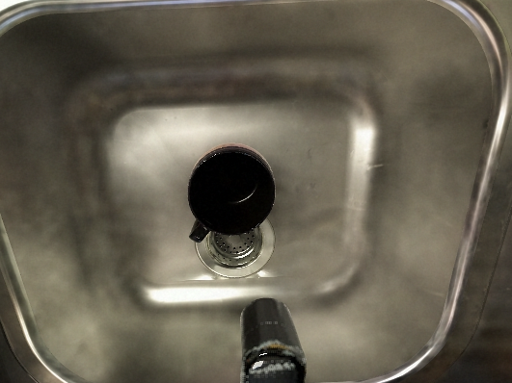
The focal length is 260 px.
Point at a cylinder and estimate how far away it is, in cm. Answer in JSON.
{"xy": [279, 339], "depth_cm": 9.2}
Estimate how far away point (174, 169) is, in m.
0.352
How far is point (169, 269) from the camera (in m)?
0.397
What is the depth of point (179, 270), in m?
0.398
